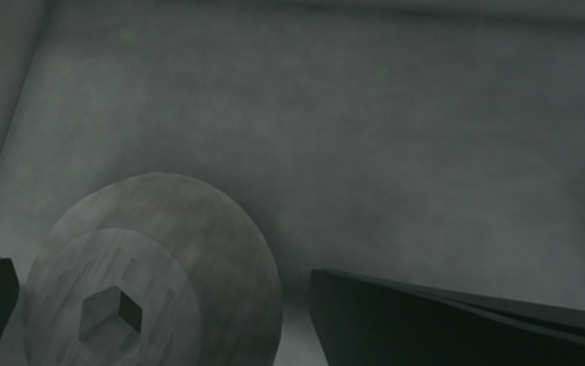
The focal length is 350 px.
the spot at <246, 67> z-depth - 0.115 meters
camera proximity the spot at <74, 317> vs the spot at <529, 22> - the spot at <74, 317>
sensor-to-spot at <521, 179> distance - 0.117 meters
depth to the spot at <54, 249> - 0.060 meters
